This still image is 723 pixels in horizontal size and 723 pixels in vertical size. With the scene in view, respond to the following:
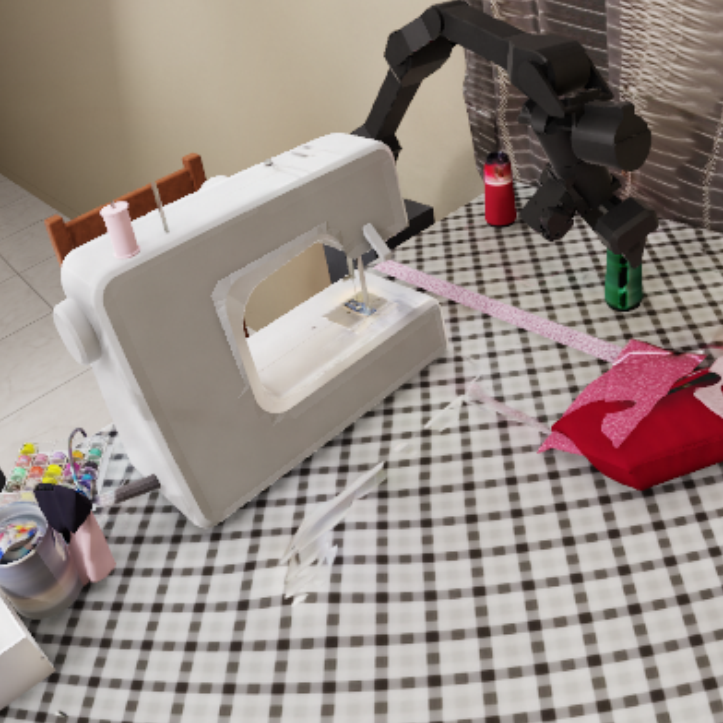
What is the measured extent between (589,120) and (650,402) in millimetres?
288

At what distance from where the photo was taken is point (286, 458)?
2.452 ft

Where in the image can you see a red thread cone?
(495,183)

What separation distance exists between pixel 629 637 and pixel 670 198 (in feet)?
2.34

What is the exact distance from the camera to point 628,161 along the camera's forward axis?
0.66 metres

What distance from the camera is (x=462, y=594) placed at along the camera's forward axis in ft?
1.99

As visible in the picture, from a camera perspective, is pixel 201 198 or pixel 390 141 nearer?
pixel 201 198

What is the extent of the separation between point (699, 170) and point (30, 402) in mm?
2078

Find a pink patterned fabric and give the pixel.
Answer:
(648, 384)

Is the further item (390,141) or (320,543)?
(390,141)

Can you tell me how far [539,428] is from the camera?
750 millimetres

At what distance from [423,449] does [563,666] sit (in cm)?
28.7

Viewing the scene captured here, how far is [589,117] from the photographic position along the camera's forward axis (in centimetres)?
67.7

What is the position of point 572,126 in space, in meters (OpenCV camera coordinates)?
(0.211, -0.233, 0.689)

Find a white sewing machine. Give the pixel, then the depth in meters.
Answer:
(242, 415), 0.698 meters

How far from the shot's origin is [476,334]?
2.957ft

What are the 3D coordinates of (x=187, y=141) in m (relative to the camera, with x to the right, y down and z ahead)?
(-0.535, -0.648, 2.110)

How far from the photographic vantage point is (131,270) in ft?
1.92

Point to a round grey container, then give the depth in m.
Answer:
(35,563), 0.608 m

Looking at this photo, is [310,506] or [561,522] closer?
[561,522]

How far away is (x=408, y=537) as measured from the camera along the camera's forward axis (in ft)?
2.19
